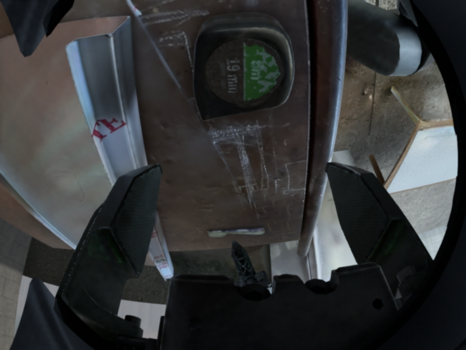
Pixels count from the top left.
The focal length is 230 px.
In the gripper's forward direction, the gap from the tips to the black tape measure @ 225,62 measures 59 millimetres.
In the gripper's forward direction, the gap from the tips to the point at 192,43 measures 96 millimetres.
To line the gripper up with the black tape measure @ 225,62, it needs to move 10 millimetres left.
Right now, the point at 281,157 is 173 millimetres from the gripper tips.
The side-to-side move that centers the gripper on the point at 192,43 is 37 millimetres left.
